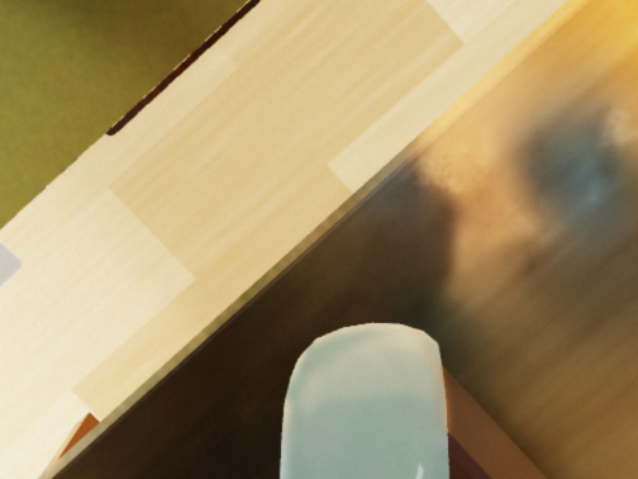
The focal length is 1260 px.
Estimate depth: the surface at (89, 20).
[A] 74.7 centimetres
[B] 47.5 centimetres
A
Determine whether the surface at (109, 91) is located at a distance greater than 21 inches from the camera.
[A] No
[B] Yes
B
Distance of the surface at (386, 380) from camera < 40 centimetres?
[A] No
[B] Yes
B
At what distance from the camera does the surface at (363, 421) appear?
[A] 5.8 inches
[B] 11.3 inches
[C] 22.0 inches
A
